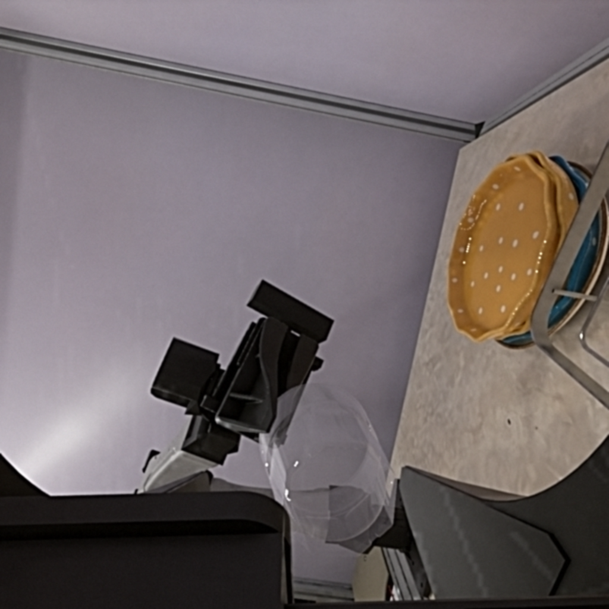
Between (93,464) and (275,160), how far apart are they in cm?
77.7

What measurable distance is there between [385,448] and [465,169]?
613mm

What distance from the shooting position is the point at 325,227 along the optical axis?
32.31 inches

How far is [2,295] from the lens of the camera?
0.81 meters

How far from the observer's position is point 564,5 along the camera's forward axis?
424mm

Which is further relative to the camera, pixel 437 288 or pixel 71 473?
pixel 71 473

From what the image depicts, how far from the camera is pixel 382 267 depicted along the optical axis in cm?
83.6

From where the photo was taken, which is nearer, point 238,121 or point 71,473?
point 238,121

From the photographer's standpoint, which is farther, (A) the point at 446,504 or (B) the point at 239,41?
(B) the point at 239,41

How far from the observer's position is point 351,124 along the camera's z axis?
2.609ft

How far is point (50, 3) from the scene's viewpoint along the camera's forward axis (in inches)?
23.91

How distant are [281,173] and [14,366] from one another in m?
0.70

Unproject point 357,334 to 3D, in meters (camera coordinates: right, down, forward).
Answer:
(0.117, 0.066, 0.853)

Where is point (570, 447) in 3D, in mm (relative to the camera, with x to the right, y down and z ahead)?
(243, 131, 355)

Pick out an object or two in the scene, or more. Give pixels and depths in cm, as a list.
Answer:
- metal wire dish rack [537, 325]: 26.1 cm
- clear cup [336, 435]: 20.7 cm

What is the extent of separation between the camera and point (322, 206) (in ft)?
2.67

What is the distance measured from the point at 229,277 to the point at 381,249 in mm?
330

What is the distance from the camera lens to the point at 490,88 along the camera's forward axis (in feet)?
2.06
